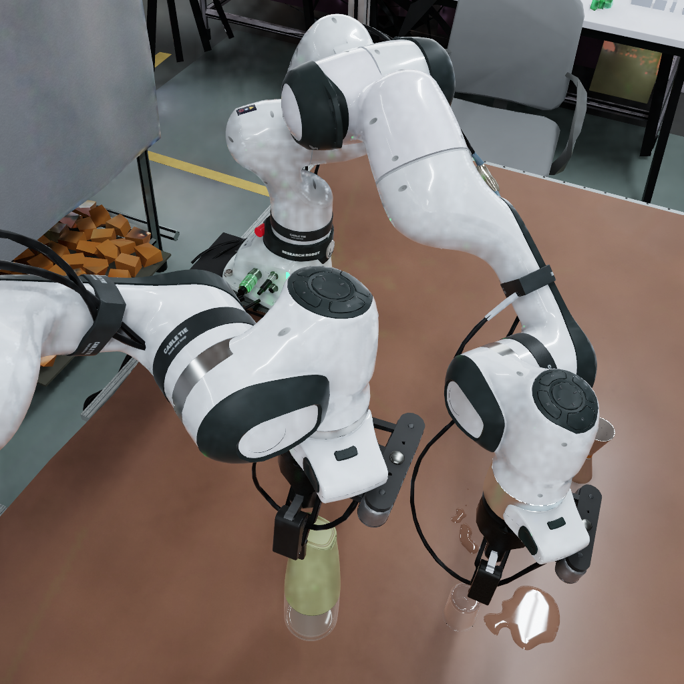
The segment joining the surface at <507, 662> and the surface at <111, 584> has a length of 55.5cm.
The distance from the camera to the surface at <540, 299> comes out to 85.0cm.
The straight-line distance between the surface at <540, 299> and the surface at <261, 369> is 41.3cm.
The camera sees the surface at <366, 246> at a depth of 160.8cm.
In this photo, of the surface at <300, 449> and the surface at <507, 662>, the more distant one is the surface at <507, 662>.
